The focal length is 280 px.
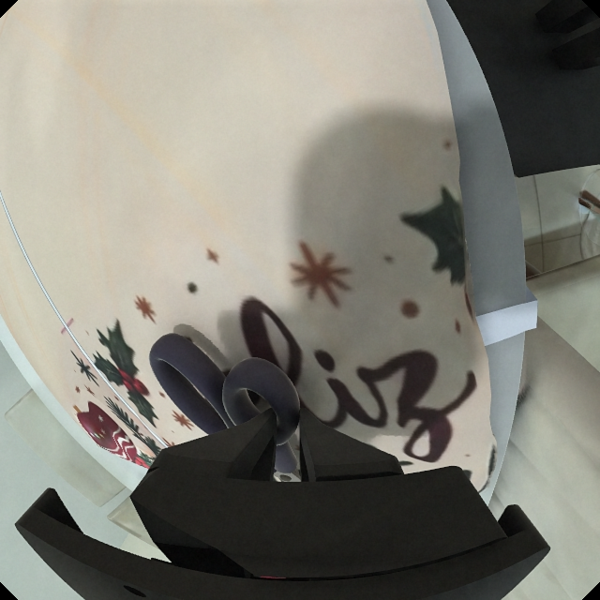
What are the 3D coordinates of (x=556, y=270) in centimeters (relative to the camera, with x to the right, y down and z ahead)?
(45.5, -5.2, 35.7)

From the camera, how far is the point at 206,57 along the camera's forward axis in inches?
2.75

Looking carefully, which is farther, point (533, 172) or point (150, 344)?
point (533, 172)

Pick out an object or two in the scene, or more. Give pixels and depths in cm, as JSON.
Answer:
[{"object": "purple handled scissors", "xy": [279, 392], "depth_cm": 11.0}, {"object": "white strip", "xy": [516, 315], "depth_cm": 8.7}]

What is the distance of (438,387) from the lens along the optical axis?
112 mm

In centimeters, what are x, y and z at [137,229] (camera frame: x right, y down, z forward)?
(-7.6, -3.3, 11.5)

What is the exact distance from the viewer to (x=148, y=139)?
0.091m

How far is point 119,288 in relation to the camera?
0.458ft

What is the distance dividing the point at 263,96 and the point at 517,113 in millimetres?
645

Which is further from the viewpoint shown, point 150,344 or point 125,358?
point 125,358

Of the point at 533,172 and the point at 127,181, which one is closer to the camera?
the point at 127,181

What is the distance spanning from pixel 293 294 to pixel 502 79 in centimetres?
66.5

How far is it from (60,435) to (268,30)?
40.82 inches

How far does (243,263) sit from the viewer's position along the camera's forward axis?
10.8 centimetres

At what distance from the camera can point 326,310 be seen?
0.355 ft

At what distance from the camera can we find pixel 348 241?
92 mm

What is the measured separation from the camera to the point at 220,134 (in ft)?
0.277

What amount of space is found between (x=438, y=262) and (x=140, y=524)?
50.42 inches
